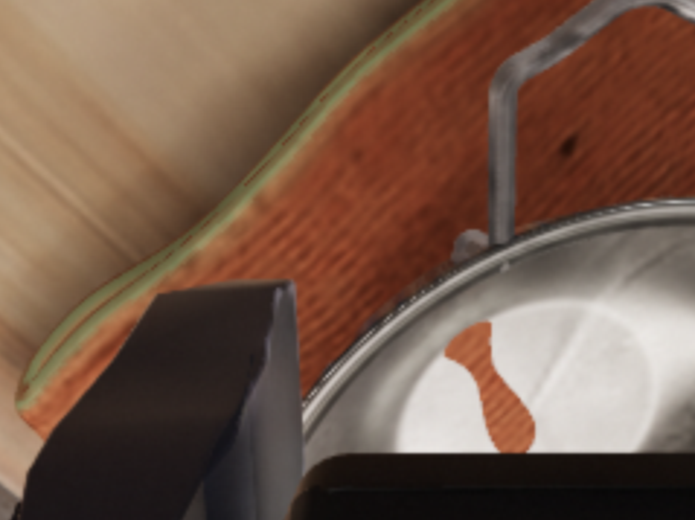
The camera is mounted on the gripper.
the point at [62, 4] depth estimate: 8 inches.
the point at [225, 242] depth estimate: 9 inches.
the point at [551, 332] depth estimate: 9 inches.
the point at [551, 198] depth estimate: 9 inches.
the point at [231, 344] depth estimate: 6 inches.
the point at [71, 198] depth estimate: 9 inches.
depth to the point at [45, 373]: 9 inches.
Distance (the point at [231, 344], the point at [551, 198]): 4 inches.
